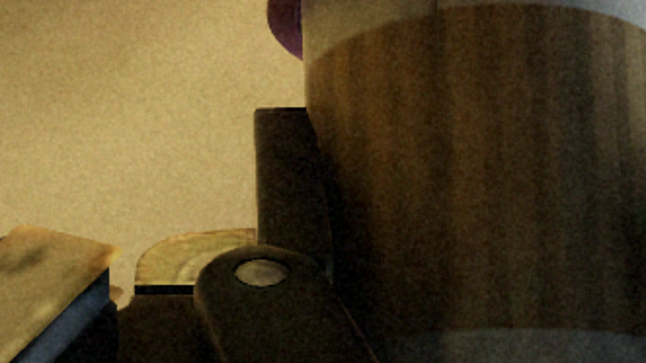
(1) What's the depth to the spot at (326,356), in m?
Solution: It's about 0.114 metres away.
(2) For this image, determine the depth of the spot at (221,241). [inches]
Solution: Approximately 5.6 inches.
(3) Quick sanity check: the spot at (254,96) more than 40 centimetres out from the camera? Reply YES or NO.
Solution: NO
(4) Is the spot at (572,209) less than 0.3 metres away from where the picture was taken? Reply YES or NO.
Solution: YES
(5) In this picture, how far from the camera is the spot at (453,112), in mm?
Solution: Approximately 146 millimetres.
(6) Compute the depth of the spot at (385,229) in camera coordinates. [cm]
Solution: I'd say 14.6 centimetres.
